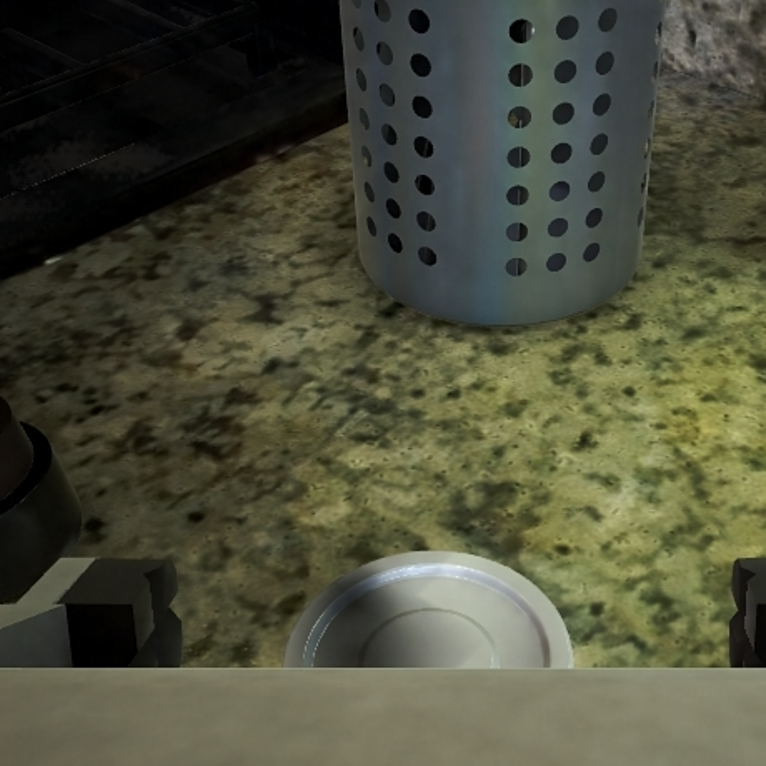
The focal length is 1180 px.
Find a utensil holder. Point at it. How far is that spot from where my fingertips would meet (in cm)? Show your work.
Where the fingertips would meet: at (455, 602), depth ≈ 16.5 cm
Utensil holder: at (576, 260), depth ≈ 44.1 cm
Forward = object depth - fingertip depth = 44.1 - 16.5 = 27.6 cm
Right of the fingertips ≈ 2.7 cm
Down from the fingertips ≈ -8.0 cm
Distance = √(forward² + right² + down²) = √(27.6² + 2.7² + (-8.0)²) = 28.9 cm
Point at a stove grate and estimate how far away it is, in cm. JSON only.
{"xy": [70, 87], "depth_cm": 50.4}
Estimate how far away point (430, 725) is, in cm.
10.0
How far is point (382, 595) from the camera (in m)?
0.211
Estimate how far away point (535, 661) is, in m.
0.201
